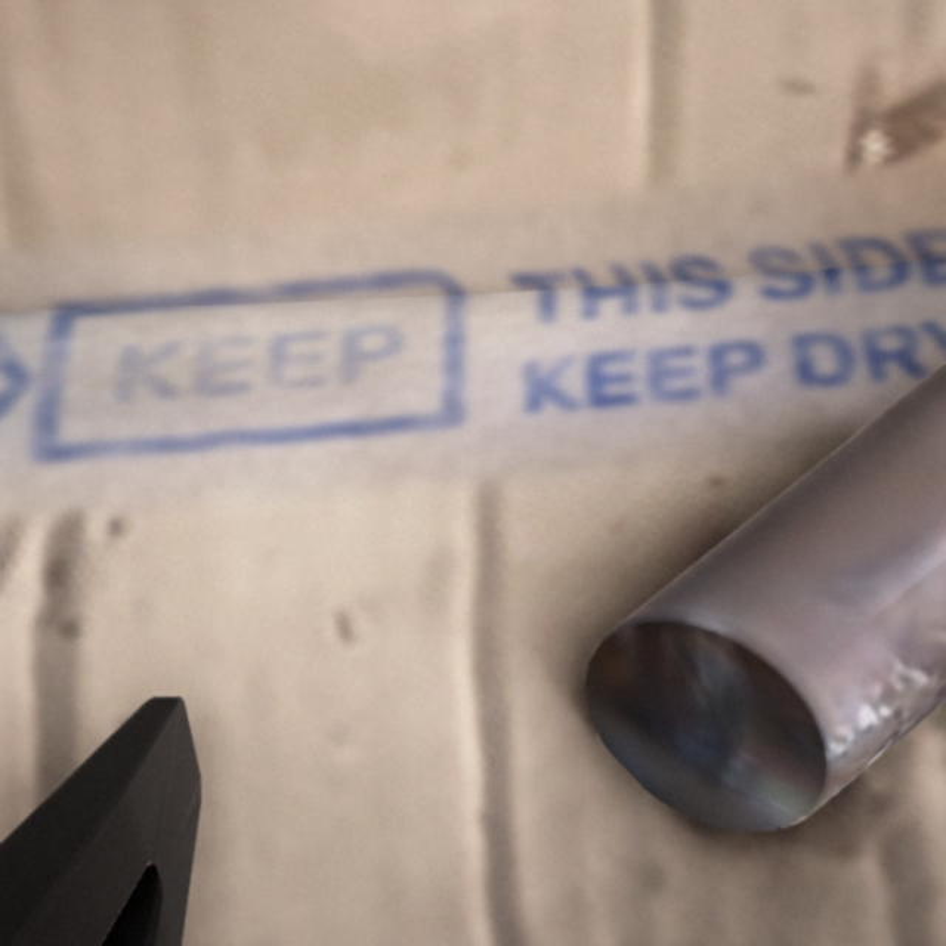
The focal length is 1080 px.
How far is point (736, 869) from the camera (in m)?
0.126
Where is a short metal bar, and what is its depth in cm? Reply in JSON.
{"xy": [738, 726], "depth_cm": 11.4}
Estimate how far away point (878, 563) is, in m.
0.109
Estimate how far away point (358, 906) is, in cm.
12.8
